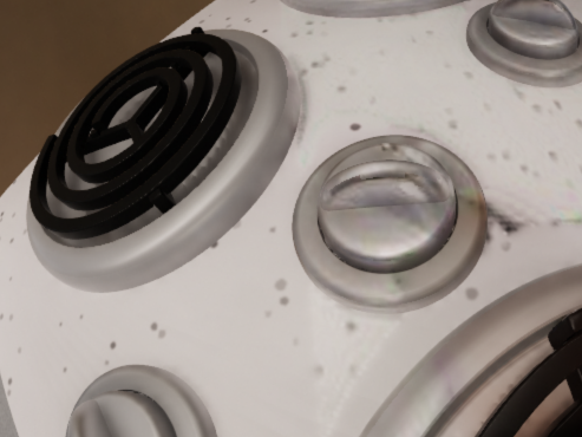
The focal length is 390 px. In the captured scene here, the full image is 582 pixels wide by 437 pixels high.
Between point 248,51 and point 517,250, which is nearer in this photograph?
point 517,250

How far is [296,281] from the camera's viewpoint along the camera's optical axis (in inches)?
4.09

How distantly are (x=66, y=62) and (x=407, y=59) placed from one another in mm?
176

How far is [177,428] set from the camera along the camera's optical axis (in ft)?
0.281

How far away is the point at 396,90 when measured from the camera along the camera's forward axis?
0.129 m

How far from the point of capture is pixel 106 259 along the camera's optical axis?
4.55 inches

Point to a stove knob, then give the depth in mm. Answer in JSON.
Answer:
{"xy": [379, 214], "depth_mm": 93}

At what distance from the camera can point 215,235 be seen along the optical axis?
0.117 m

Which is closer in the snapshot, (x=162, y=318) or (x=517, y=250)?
(x=517, y=250)

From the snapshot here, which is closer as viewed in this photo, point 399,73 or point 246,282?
point 246,282

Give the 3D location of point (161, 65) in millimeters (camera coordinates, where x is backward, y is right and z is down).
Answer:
(-163, -59, -70)

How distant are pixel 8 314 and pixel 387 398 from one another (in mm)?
155

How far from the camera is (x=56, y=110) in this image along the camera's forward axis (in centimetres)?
19.0

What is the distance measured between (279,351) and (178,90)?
101 mm

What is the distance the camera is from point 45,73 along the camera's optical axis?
6.88 inches

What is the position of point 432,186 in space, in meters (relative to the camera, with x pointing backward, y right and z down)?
(-0.086, 0.033, -0.007)

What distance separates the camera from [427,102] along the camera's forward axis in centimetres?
12.1
